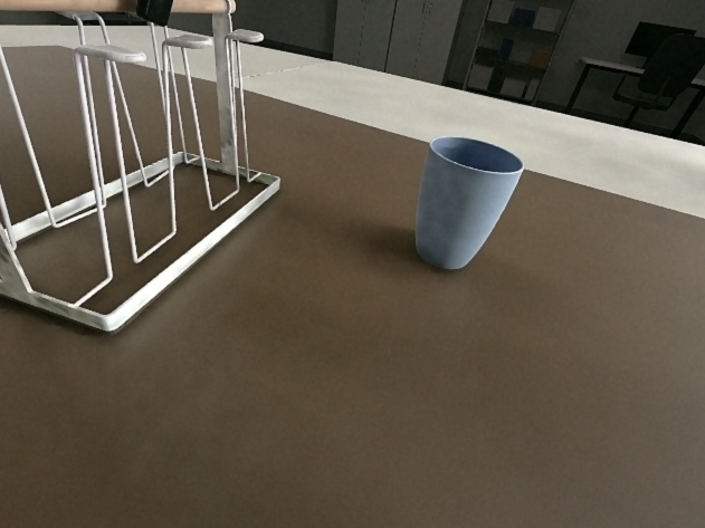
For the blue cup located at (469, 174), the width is 6.9 centimetres.
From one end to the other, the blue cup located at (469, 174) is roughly 12.1 centimetres.
